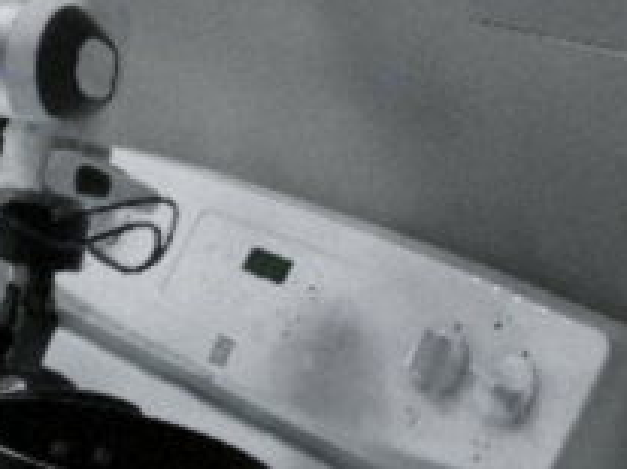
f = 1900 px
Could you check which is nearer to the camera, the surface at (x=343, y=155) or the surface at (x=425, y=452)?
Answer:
surface at (x=425, y=452)
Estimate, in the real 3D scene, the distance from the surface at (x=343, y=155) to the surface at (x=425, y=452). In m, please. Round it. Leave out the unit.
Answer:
0.4
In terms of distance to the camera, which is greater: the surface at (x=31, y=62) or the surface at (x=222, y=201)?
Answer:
surface at (x=222, y=201)
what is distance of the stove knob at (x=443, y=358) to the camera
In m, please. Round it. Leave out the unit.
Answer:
1.4
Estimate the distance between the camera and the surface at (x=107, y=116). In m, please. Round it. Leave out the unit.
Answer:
1.5
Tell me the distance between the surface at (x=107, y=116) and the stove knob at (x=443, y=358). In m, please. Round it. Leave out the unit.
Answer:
0.3
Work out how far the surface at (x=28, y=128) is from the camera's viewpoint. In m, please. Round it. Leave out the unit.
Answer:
1.5
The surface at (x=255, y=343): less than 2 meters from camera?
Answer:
Yep.
